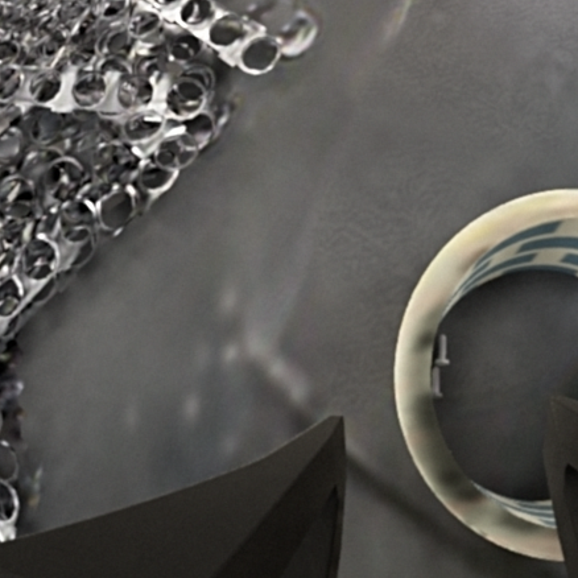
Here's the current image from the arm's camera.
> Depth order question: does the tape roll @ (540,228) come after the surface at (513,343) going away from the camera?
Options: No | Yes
No
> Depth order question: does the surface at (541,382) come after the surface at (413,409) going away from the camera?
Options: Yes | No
Yes
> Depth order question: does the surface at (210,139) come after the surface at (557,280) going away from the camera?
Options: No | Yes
Yes
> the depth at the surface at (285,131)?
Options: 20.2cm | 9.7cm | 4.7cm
20.2cm
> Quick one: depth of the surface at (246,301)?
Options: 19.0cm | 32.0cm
19.0cm
